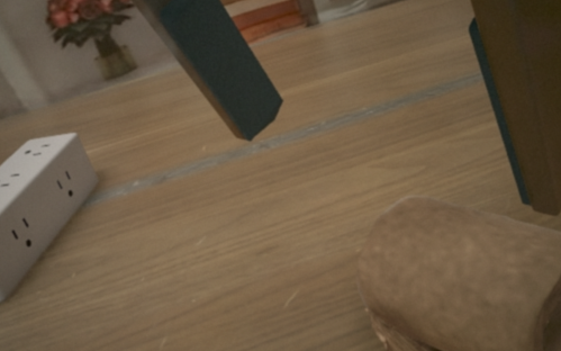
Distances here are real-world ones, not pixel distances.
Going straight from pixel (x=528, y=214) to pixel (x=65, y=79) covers 544 mm.
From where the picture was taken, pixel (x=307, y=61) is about 602 mm away.
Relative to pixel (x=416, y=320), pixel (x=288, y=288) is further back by 89 mm.
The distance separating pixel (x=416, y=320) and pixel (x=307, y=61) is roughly 423 mm.
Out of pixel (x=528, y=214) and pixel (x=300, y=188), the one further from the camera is pixel (x=300, y=188).
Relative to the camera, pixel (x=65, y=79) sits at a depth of 674 mm.
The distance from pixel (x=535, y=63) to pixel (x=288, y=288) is 223 mm.
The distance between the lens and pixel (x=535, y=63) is 102 mm.
